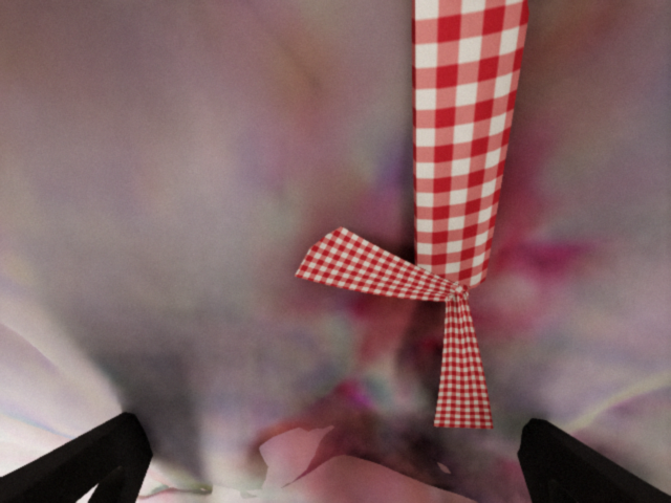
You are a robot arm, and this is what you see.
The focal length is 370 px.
Prompt: Which is farther out, point <436, 26> or point <297, 236>?
Response: Point <297, 236>

Prompt: In this image, which is closer: the red checked strap at <455, 95> or point <333, 483>?
Response: The red checked strap at <455, 95>

Prompt: If I'm looking through this camera, how far away is point <192, 496>?
Response: 10.0 centimeters

Prompt: closest to cam between point <172, 123> and point <216, 368>?
Response: Point <172, 123>

Prompt: From the camera, how far is point <331, 436>?
Response: 9.7 centimeters

